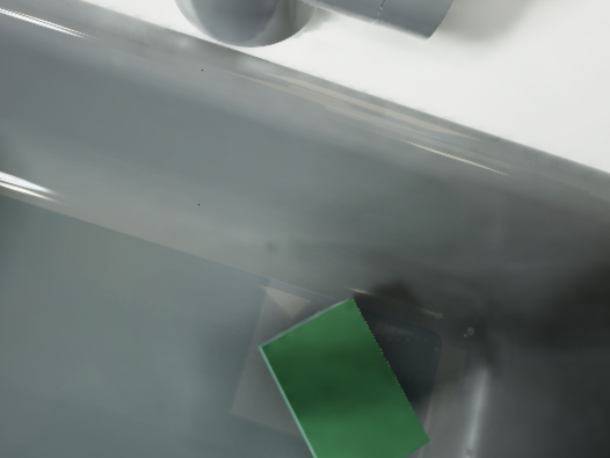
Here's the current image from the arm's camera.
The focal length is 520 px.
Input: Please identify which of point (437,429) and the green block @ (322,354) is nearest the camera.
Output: The green block @ (322,354).
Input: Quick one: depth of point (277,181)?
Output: 138 millimeters.
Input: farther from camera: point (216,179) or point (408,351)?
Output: Point (408,351).
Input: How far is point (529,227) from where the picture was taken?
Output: 126 millimeters.
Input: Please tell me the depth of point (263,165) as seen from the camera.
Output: 132 millimeters.
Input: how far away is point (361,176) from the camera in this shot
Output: 125 millimeters.
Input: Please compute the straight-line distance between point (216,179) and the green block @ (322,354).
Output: 56 millimeters.
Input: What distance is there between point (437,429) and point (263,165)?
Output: 98 millimeters.
